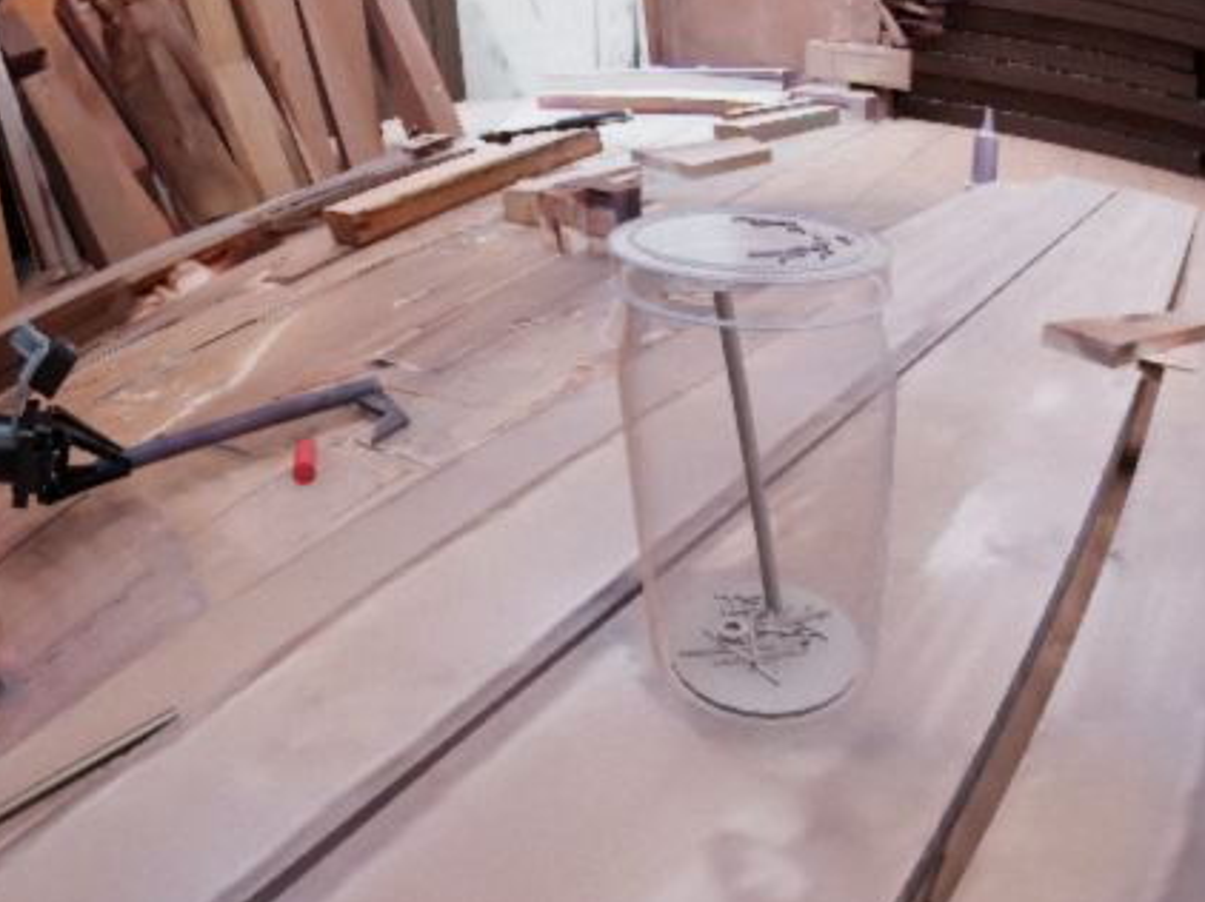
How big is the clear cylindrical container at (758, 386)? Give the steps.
Real span ≈ 16.8 cm
Edge pixels: (748, 205), (760, 724)
Span in the image = sqrt((760 - 748)^2 + (724 - 205)^2) = 519 px
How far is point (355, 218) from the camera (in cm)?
114.7
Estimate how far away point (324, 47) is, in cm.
160.7
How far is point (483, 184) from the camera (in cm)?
137.9
